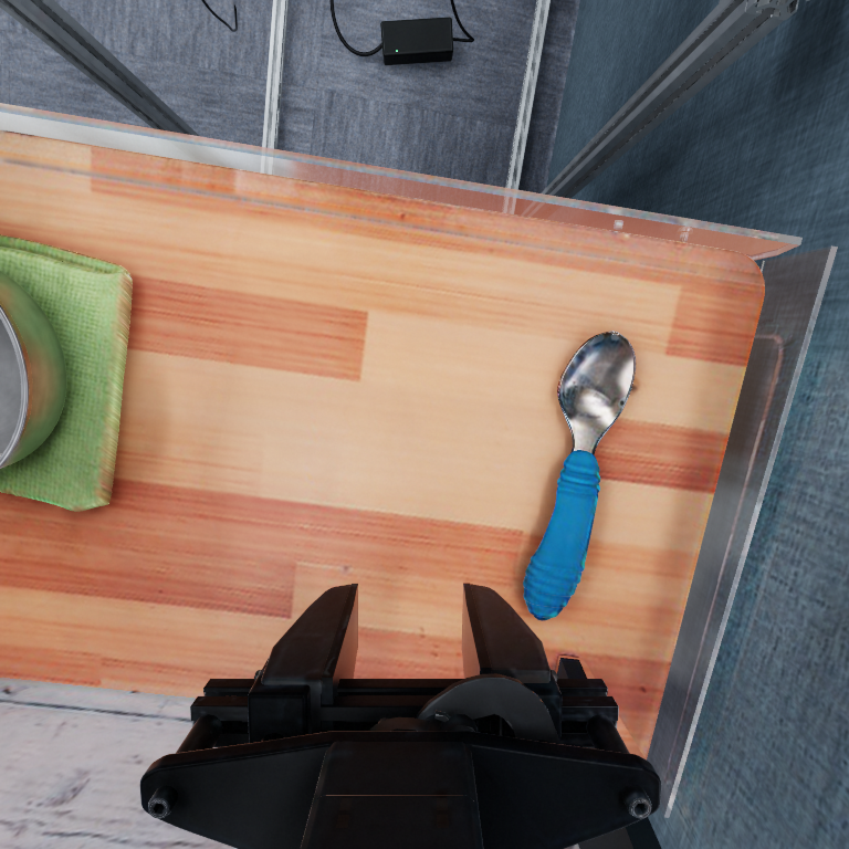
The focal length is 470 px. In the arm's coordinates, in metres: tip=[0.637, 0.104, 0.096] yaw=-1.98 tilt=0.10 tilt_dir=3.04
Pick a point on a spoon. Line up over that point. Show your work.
Spoon: at (606, 389)
Spot straight below the gripper: (410, 534)
Gap right in the image ≈ 0.088 m
Gap up in the image ≈ 0.070 m
Image right, in the arm's axes = (cos(yaw), sin(yaw)) = (cos(-1.98), sin(-1.98)) = (-0.398, -0.917)
Image up, in the arm's axes = (-sin(yaw), cos(yaw)) = (0.917, -0.398)
Move = gap right × image right + gap up × image up = 0.088 × (-0.398, -0.917) + 0.070 × (0.917, -0.398) = (0.029, -0.109) m
Target = tip + move = (0.637, 0.104) + (0.029, -0.109) = (0.666, -0.005) m
Distance to move = √(0.029² + (-0.109)²) = 0.113 m
Lined up to begin with (within 0.02 m)? 0.113 ≥ 0.02, so no
